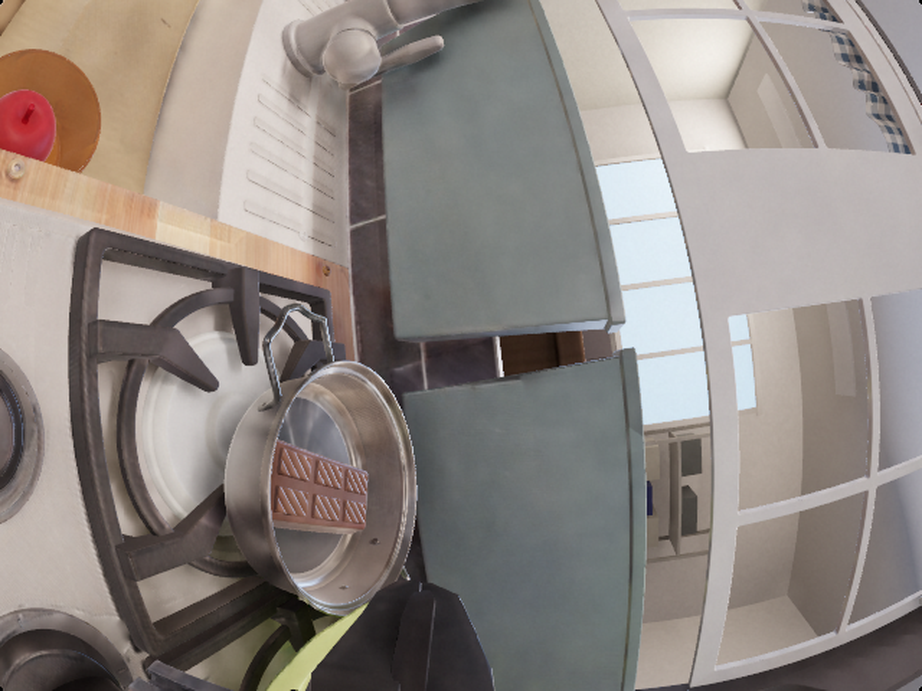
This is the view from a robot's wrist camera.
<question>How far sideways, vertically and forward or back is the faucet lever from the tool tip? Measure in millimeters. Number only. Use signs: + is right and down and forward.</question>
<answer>-49, -243, 104</answer>
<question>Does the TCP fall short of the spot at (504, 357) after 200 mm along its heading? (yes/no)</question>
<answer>yes</answer>
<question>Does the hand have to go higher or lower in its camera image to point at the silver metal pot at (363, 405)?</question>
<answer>up</answer>
